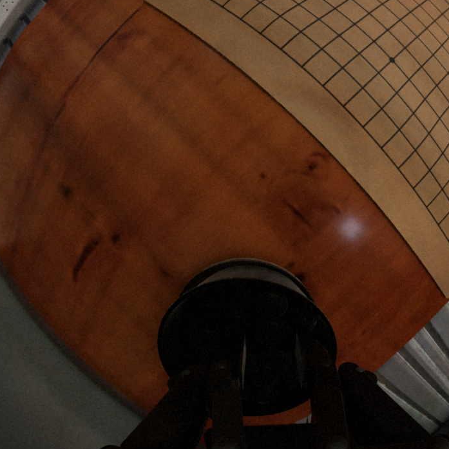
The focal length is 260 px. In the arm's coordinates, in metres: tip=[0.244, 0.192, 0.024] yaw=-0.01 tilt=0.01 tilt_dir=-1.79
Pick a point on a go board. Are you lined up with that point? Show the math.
Go board: at (435, 32)
Spot straight below the gripper: (270, 336)
Error right in the image ≈ 0.167 m
Error up in the image ≈ 0.261 m
Image right, in the arm's axes = (cos(yaw), sin(yaw)) = (cos(-0.01), sin(-0.01)) = (1.000, -0.010)
Image up, in the arm's axes = (-sin(yaw), cos(yaw)) = (0.010, 1.000)
Move = error right * image right + error up * image up = 0.167 * (1.000, -0.010) + 0.261 * (0.010, 1.000) = (0.170, 0.259) m
Target = tip + move = (0.244, 0.192) + (0.170, 0.259) = (0.414, 0.451) m
Length of the move = sqrt(0.170^2 + 0.259^2) = 0.310 m
Lined up (within 0.02 m)? 0.310 >= 0.02, so no
